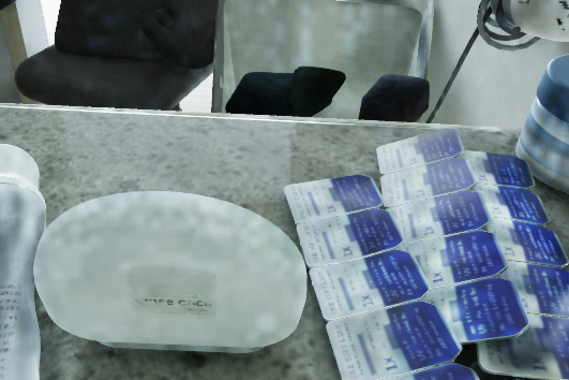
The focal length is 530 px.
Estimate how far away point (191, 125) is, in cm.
32.6
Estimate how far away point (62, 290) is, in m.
0.149
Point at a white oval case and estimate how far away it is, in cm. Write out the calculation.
Pixel: (134, 292)
Edge pixels: (34, 264), (306, 276)
Span in pixels = √((306 − 34)² + (276 − 264)²) = 272 px
Physical span ≈ 7.4 cm
Distance from the camera = focal length × physical span / span in pixels = 530 × 7.4 / 272 = 14.4 cm
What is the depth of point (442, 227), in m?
0.239
